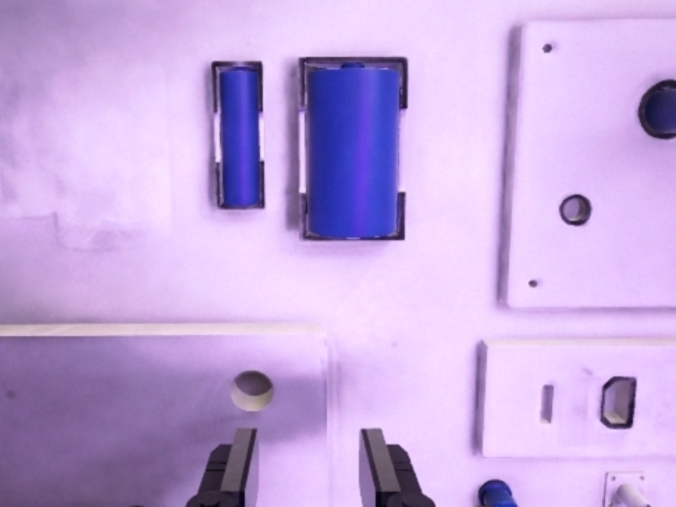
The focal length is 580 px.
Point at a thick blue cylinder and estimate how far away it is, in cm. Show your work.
Position in the image: (356, 154)
Endpoints: (352, 62), (352, 238)
Size in the image = 238 − 62 = 176 px
Physical size ≈ 6.2 cm
Depth = focal length × physical size / size in the image = 580 × 6.2 / 176 = 20.4 cm
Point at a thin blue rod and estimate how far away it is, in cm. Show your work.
Position in the image: (237, 114)
Endpoints: (238, 69), (241, 205)
Size in the image = √((241 − 238)² + (205 − 69)²) = 136 px
Physical size ≈ 5.0 cm
Depth = focal length × physical size / size in the image = 580 × 5.0 / 136 = 21.3 cm
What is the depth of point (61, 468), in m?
0.240
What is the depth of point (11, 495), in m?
0.242
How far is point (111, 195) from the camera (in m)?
0.234
